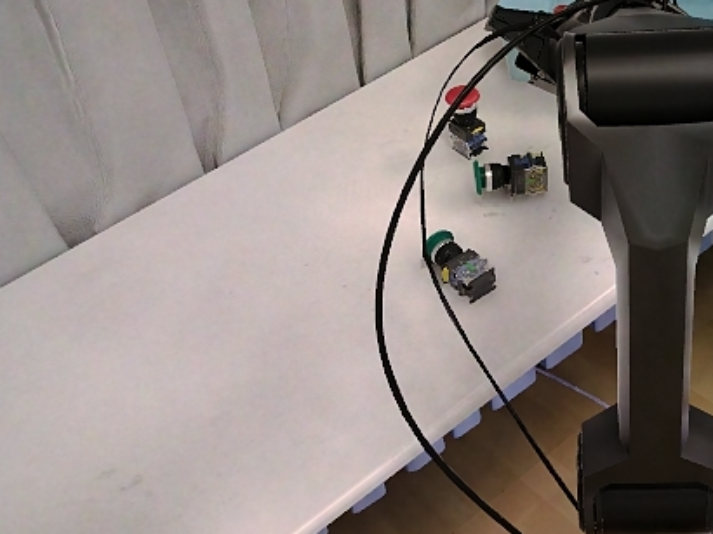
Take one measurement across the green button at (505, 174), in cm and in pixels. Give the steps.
Physical span ≈ 7.9 cm
Edges: (473, 177), (547, 171)
Span in pixels = √((547 − 473)² + (177 − 171)²) = 74 px
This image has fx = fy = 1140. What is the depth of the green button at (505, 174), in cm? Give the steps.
Distance from the camera = focal length × physical span / span in pixels = 1140 × 7.9 / 74 = 121.7 cm
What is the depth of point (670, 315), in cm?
60.7
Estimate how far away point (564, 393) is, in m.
1.947
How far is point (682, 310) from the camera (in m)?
0.605
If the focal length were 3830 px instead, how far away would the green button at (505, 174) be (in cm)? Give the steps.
Distance from the camera = focal length × physical span / span in pixels = 3830 × 7.9 / 74 = 408.9 cm
